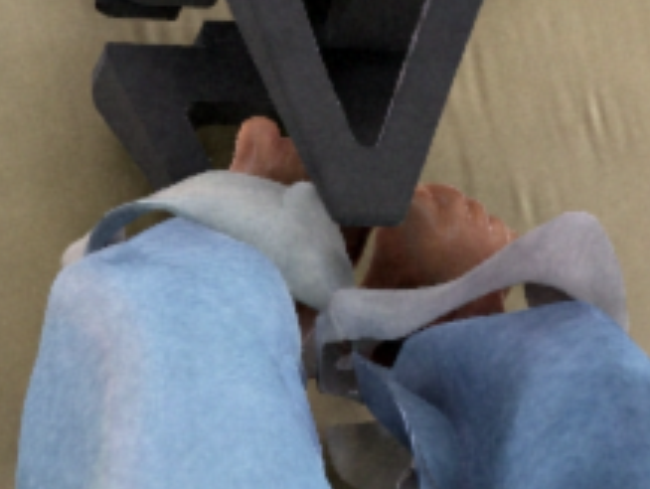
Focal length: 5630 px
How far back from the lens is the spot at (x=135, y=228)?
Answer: about 1191 millimetres
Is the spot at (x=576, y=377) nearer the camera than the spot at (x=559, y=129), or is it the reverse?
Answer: the spot at (x=576, y=377)
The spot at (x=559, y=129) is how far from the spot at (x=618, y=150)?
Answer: about 14 millimetres
